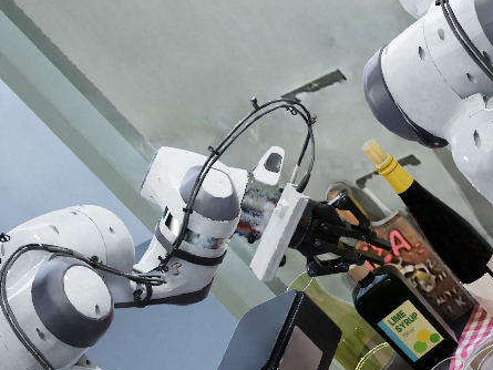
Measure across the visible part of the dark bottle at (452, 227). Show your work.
Real span ≈ 6.4 cm
Opposite edges: (432, 246), (463, 218)
Span in pixels = √((463 - 432)² + (246 - 218)²) = 42 px
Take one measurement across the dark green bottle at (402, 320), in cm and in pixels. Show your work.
Real span ≈ 8.9 cm
Opposite edges: (382, 338), (425, 300)
Span in pixels = √((425 - 382)² + (338 - 300)²) = 57 px
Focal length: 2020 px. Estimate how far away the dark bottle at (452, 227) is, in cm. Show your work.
Depth = focal length × real span / span in pixels = 2020 × 6.4 / 42 = 307.8 cm
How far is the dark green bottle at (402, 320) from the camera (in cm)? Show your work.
Depth = focal length × real span / span in pixels = 2020 × 8.9 / 57 = 315.4 cm
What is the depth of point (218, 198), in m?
2.642
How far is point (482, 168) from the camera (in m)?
2.016
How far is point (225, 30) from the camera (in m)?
3.028
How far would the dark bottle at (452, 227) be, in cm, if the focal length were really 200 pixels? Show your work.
Depth = focal length × real span / span in pixels = 200 × 6.4 / 42 = 30.5 cm
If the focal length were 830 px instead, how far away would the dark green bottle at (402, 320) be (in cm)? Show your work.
Depth = focal length × real span / span in pixels = 830 × 8.9 / 57 = 129.6 cm
